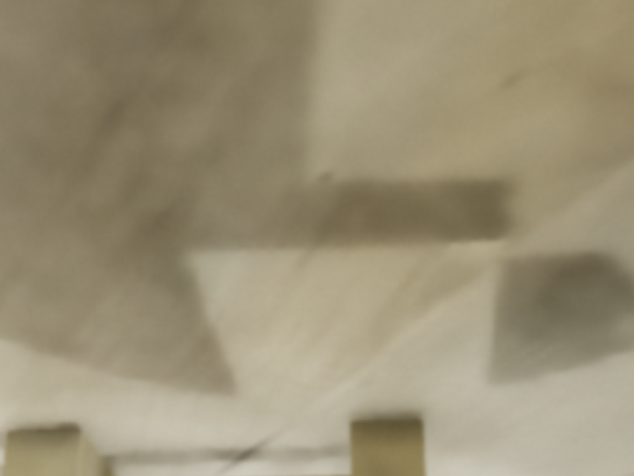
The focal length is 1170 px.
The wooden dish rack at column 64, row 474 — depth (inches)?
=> Roughly 8.9 in.
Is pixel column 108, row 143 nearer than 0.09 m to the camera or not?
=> Nope
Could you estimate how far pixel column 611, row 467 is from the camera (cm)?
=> Close to 26.4 cm.
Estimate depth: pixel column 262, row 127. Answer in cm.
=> Approximately 13.2 cm.
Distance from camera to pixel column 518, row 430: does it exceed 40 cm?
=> Nope
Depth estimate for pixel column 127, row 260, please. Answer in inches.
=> I'd say 6.4 in.
